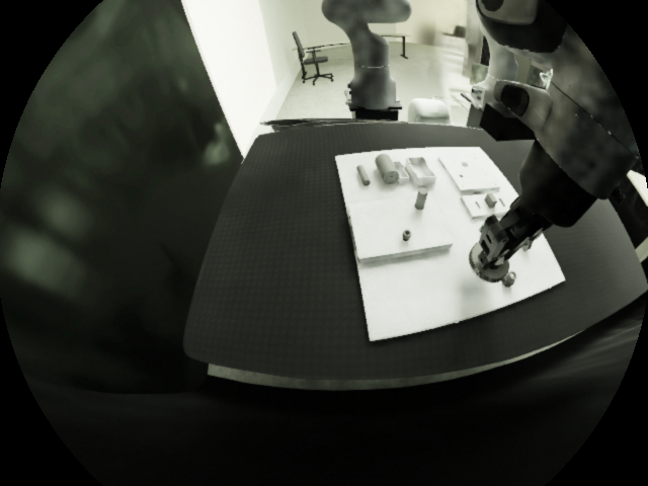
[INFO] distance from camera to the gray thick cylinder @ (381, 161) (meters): 0.402
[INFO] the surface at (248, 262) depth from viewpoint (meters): 0.358
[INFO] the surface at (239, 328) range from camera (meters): 0.296
